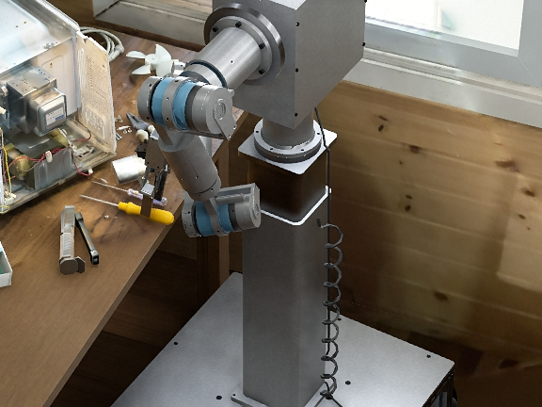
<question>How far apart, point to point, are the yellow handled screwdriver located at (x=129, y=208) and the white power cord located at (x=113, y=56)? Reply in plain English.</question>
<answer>The distance from the yellow handled screwdriver located at (x=129, y=208) to the white power cord located at (x=113, y=56) is 0.5 metres.</answer>
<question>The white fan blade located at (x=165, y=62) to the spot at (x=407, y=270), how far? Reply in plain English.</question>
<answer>In the real scene, the white fan blade located at (x=165, y=62) and the spot at (x=407, y=270) are separated by 0.9 metres, point to point.</answer>
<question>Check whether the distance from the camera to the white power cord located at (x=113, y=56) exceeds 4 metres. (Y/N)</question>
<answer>Y</answer>
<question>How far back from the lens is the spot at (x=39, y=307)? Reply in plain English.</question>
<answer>Measured from the camera, the spot at (x=39, y=307) is 4.3 metres away.</answer>
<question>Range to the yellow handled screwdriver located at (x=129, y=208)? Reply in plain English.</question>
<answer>The estimated depth of the yellow handled screwdriver located at (x=129, y=208) from the camera is 4.5 metres.</answer>
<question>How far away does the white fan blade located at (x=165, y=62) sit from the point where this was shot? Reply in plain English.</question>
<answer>The photo places the white fan blade located at (x=165, y=62) at a depth of 4.9 metres.</answer>
